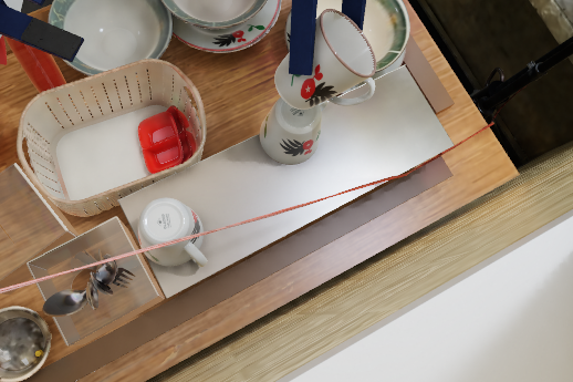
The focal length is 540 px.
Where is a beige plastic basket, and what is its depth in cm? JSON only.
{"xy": [91, 169], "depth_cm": 79.8}
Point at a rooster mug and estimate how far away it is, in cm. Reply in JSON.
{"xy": [352, 48], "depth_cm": 60.0}
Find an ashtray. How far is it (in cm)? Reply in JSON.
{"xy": [6, 326], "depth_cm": 73.2}
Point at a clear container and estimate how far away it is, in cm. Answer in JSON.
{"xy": [17, 197], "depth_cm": 69.8}
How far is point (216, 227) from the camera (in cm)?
71.1
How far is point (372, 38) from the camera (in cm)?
86.9
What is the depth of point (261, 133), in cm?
72.8
